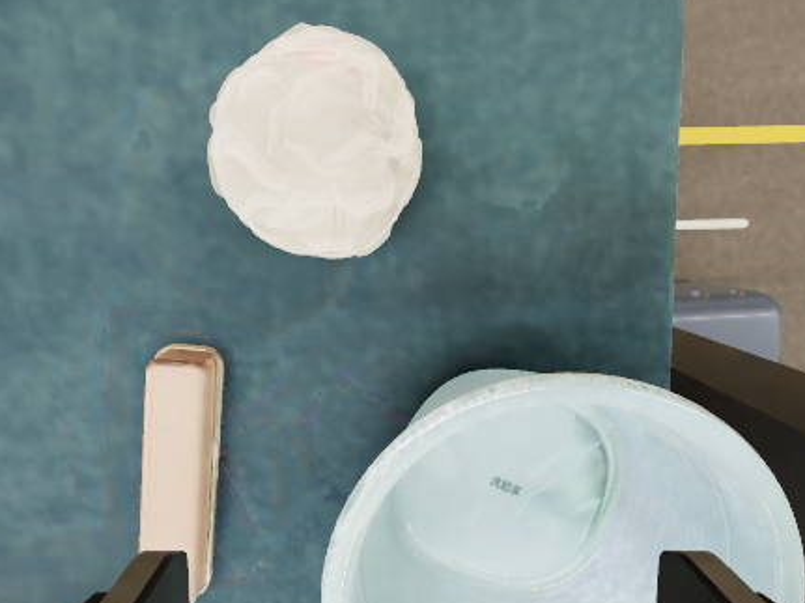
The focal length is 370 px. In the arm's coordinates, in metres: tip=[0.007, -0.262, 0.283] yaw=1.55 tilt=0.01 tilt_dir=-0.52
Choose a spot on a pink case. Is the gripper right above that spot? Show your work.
Pink case: at (169, 478)
Where the gripper would land: (393, 314)
Offset right in the image ≈ -0.161 m
Offset up in the image ≈ -0.112 m
Image right, in the arm's axes = (cos(yaw), sin(yaw)) = (cos(1.55), sin(1.55)) = (0.021, 1.000)
Image up, in the arm's axes = (-sin(yaw), cos(yaw)) = (-1.000, 0.021)
Move = offset right × image right + offset up × image up = -0.161 × (0.021, 1.000) + (-0.112) × (-1.000, 0.021) = (0.109, -0.163) m
Goal = tip + move = (0.007, -0.262) + (0.109, -0.163) = (0.116, -0.425) m
Distance to move = √(0.109² + (-0.163)²) = 0.196 m
Lined up (within 0.02 m)? 0.196 ≥ 0.02, so no
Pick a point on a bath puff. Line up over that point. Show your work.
Bath puff: at (296, 101)
Where the gripper would land: (393, 314)
Offset right in the image ≈ -0.048 m
Offset up in the image ≈ 0.126 m
Image right, in the arm's axes = (cos(yaw), sin(yaw)) = (cos(1.55), sin(1.55)) = (0.021, 1.000)
Image up, in the arm's axes = (-sin(yaw), cos(yaw)) = (-1.000, 0.021)
Move = offset right × image right + offset up × image up = -0.048 × (0.021, 1.000) + 0.126 × (-1.000, 0.021) = (-0.127, -0.045) m
Goal = tip + move = (0.007, -0.262) + (-0.127, -0.045) = (-0.120, -0.307) m
Distance to move = √((-0.127)² + (-0.045)²) = 0.135 m
Lined up before moving (within 0.02 m)? 0.135 ≥ 0.02, so no
